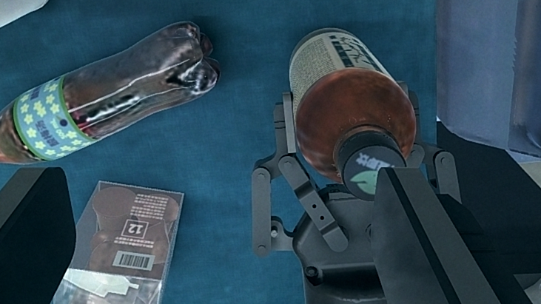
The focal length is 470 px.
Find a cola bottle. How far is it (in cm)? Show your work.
Location: (135, 71)
Edge pixels: (76, 69), (108, 135)
Size in pixels = sqrt((108 - 76)**2 + (135 - 69)**2) = 73 px
True size ~ 5.8 cm
Distance = focal length * true size / size in pixels = 470 * 5.8 / 73 = 37.3 cm
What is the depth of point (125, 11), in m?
0.395
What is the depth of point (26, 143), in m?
0.373
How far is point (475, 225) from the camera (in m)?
0.080
